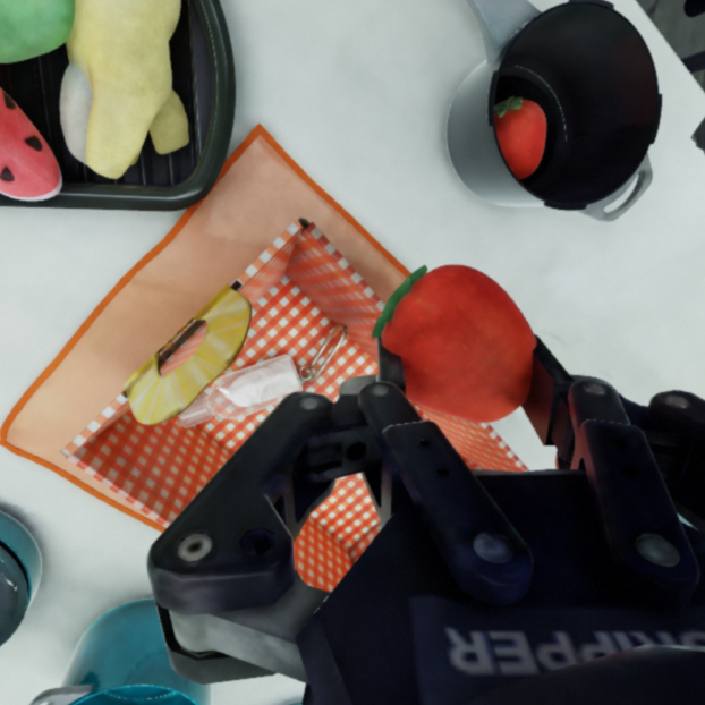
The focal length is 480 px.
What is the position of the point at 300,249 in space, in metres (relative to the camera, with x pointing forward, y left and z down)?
(0.275, 0.030, -0.059)

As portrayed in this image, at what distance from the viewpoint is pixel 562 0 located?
1.117 feet

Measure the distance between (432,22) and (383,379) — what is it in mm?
308

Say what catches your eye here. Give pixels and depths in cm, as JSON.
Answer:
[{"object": "pale yellow plush toy", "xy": [121, 62], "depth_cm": 24.1}, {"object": "red toy fruit", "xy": [485, 342], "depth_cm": 14.3}, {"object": "pot", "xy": [577, 94], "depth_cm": 34.3}]

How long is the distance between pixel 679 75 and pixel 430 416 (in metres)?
0.342

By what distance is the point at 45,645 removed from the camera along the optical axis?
0.395 meters

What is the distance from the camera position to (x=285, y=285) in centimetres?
34.4

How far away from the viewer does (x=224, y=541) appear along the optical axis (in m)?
0.082

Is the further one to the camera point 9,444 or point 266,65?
point 9,444

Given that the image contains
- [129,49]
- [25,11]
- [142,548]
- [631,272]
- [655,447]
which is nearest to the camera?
[655,447]

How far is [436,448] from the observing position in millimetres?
97

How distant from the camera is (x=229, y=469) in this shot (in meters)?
0.099

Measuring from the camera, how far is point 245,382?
33.9 cm

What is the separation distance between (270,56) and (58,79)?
0.426ft

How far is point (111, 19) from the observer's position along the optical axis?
231 millimetres

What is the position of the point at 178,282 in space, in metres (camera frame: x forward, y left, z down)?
(0.338, 0.122, -0.049)

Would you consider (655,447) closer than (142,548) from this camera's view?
Yes

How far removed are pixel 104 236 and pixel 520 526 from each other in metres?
0.324
